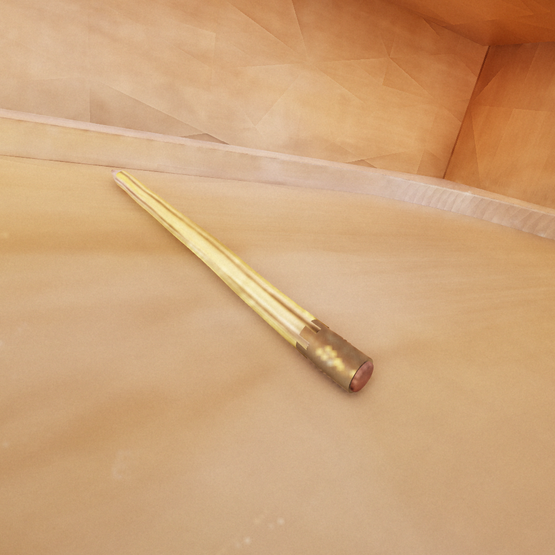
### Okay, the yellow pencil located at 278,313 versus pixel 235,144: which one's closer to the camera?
The yellow pencil located at 278,313

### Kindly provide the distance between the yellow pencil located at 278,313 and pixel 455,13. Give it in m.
0.323 m

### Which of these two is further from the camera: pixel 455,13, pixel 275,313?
Pixel 455,13

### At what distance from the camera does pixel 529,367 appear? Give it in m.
0.088 m

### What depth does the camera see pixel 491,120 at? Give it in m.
0.352 m

